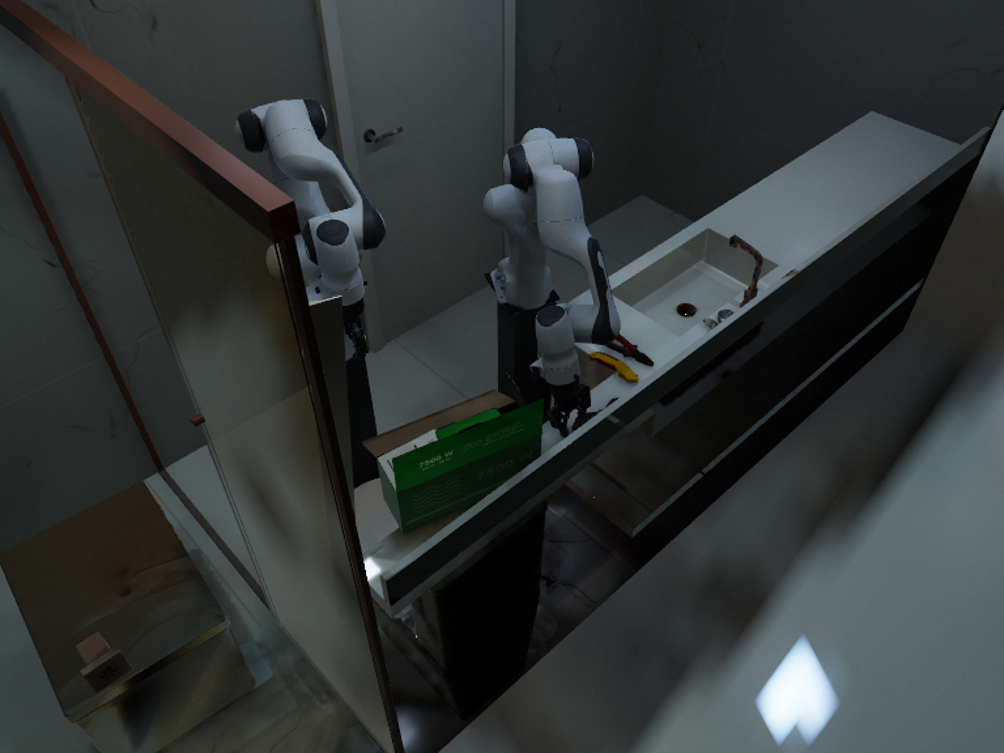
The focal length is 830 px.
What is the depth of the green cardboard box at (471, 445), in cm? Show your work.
Physical size ≈ 42.2 cm
Edges: (382, 490), (543, 409)
Size in pixels = √((543 − 382)² + (490 − 409)²) = 180 px
Depth = focal length × physical size ÷ size in pixels = 830 × 42.2 ÷ 180 = 194.6 cm
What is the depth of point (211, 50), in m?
2.49
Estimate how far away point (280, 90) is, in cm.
272.6
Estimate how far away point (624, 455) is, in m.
2.88
